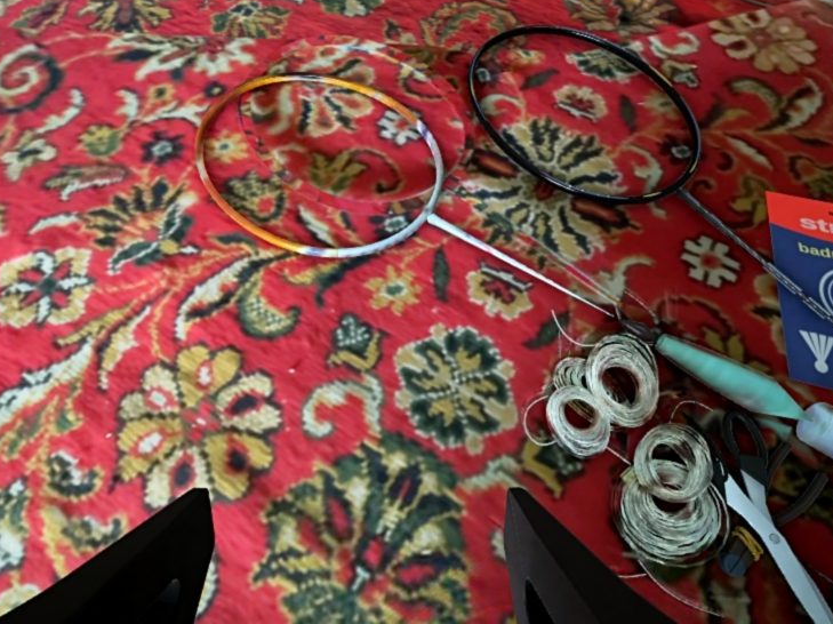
Ignoring sideways offset, the black handled scissors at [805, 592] are ahead of the fingertips along the approach axis by 13.9 centimeters.
Ignoring sideways offset, the white string coils at [643, 468] is ahead of the fingertips along the approach axis by 18.1 centimeters.
Ignoring sideways offset, the dark brown handled pliers at [736, 559] are ahead of the fingertips along the approach axis by 15.5 centimeters.
Ignoring sideways offset, the spot at [789, 288] is ahead of the fingertips along the approach axis by 28.4 centimeters.
Ignoring sideways offset, the spot at [744, 394] is ahead of the fingertips along the approach axis by 21.2 centimeters.
Ignoring sideways offset, the spot at [549, 388] is ahead of the fingertips along the approach axis by 22.5 centimeters.
Lining the jaws up with the black handled scissors requires a translation of 25.5 centimeters to the right and 20.0 centimeters down.
